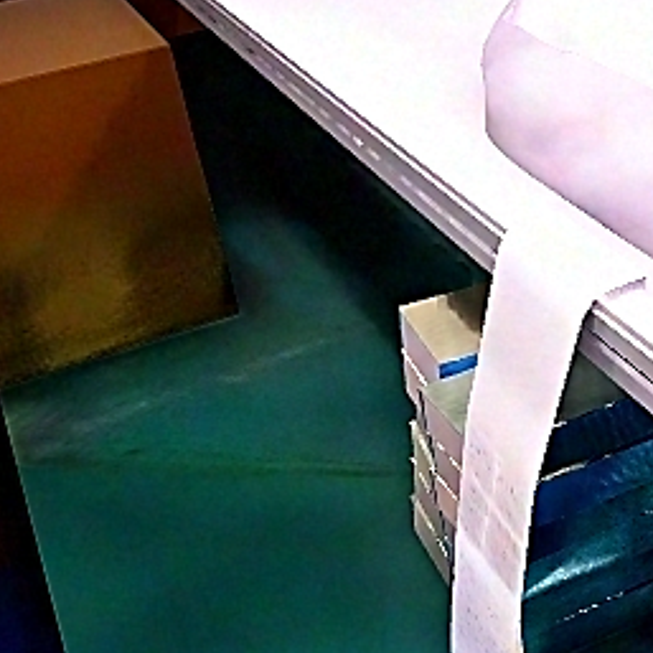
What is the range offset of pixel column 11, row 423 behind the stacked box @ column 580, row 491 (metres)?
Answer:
It's 0.618 m deeper.
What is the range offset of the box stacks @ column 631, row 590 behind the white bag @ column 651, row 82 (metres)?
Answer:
It's 0.323 m deeper.
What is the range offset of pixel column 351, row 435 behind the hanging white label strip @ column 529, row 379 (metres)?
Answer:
It's 0.640 m deeper.
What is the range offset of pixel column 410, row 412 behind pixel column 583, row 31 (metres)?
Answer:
It's 0.618 m deeper.
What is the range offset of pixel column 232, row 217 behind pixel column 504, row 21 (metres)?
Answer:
It's 1.105 m deeper.
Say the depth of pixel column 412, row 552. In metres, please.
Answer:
It's about 1.149 m away.
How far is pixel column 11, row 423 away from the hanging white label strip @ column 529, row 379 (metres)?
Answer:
Approximately 0.948 m.
